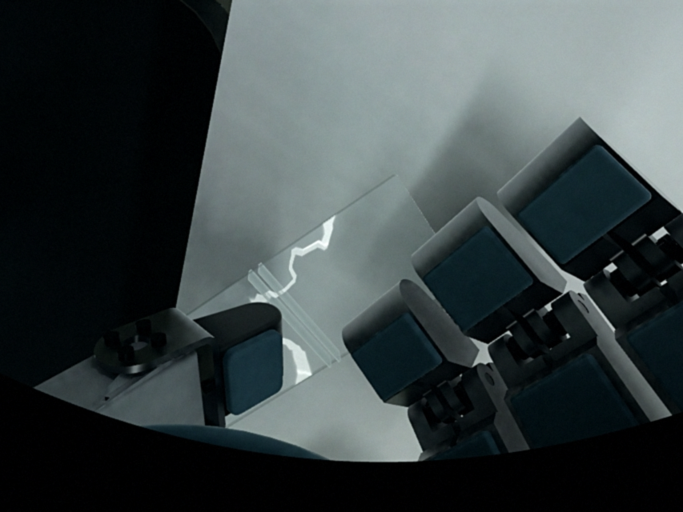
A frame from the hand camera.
Prompt: How far is the spot at 496,304 from me, looking through this camera, in centimetres? Digits only.
Response: 12.1

Prompt: Which is farther out, the spot at 162,250 or the spot at 193,41?
Response: spot at 162,250

Prompt: Ranking the spot at 104,73 and the spot at 372,7 by distance from the camera, which comes out farther?
Response: spot at 104,73

Prompt: Give me the range from the camera to the spot at 621,239. Give it in centimetres. Digits only.
Response: 11.0

